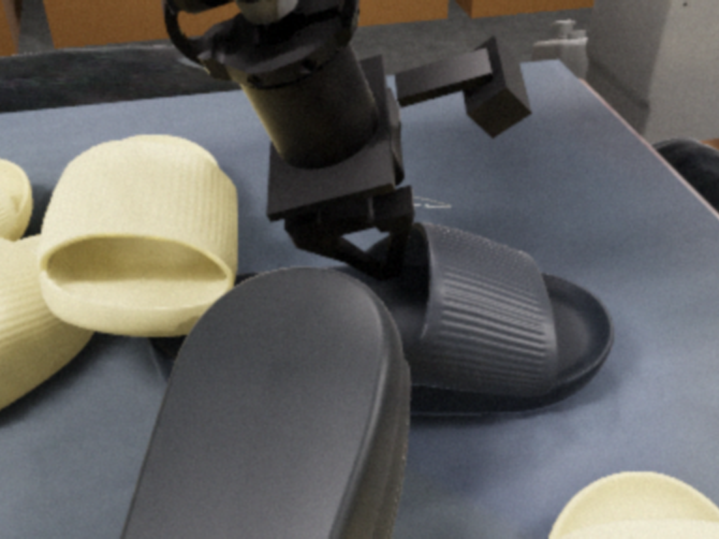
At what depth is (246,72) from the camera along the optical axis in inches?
14.46

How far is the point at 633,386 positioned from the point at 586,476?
0.076 meters

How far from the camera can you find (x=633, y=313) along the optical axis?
1.727ft

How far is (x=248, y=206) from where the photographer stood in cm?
61.5

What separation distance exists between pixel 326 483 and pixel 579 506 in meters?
0.135

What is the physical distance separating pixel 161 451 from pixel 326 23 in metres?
0.203

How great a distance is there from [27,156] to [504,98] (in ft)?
1.423

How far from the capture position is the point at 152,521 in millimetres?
335

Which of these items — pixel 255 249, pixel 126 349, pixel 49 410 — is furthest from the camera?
pixel 255 249

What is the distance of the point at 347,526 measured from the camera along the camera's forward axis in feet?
1.040

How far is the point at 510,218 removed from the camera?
1.992ft

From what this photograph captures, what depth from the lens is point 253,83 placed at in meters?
0.374

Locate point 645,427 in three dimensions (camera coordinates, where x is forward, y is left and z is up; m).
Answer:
(0.453, -0.161, -0.089)

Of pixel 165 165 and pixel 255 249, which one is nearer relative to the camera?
pixel 165 165

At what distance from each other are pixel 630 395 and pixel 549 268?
12.0cm

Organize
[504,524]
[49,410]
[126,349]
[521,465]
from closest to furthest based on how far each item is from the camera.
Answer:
[504,524], [521,465], [49,410], [126,349]

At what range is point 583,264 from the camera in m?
0.565

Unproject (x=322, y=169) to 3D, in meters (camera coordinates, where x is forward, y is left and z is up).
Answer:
(0.411, 0.018, 0.050)

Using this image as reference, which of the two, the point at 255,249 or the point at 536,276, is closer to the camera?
the point at 536,276

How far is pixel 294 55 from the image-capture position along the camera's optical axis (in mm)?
363

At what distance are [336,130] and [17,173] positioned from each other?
30.5cm

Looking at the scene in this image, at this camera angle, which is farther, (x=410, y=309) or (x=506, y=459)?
(x=410, y=309)

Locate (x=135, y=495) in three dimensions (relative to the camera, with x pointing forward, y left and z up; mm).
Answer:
(345, 93, -94)
